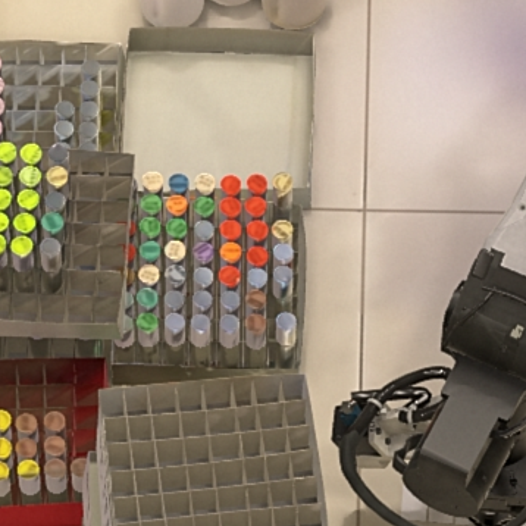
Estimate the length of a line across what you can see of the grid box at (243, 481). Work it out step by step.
Actual size ≈ 14.5 cm
Edge pixels: (110, 494), (321, 475)
Size in pixels = √((321 − 110)² + (494 − 475)²) = 212 px
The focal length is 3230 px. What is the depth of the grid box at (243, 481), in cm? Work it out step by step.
Depth = focal length × actual size / size in pixels = 3230 × 14.5 / 212 = 220.9 cm
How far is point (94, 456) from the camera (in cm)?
231.6
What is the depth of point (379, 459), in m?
2.309
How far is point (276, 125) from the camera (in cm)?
256.6
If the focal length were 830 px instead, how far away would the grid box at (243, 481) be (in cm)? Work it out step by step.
Depth = focal length × actual size / size in pixels = 830 × 14.5 / 212 = 56.8 cm
